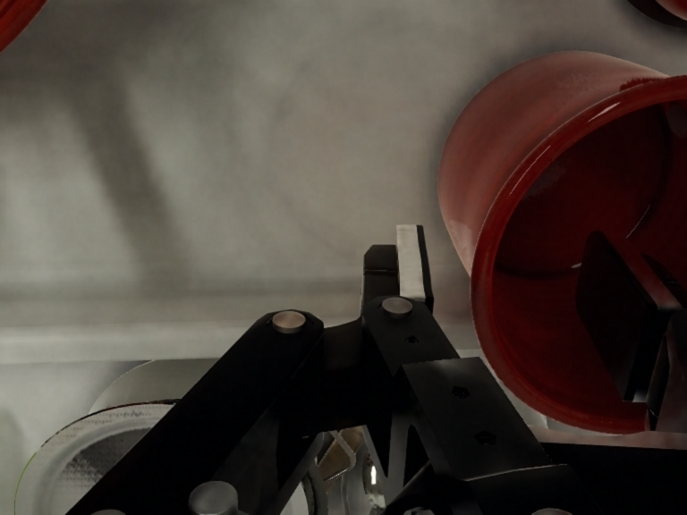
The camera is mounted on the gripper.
Closer to the TCP: point (683, 43) or point (381, 174)?
Point (381, 174).

Point (291, 289) sits on which side of the fingers, left or right?
Left.

How far ahead of the fingertips, along the gripper's axis, is point (291, 289)? Use centimeters.
Approx. 6.0 centimetres.

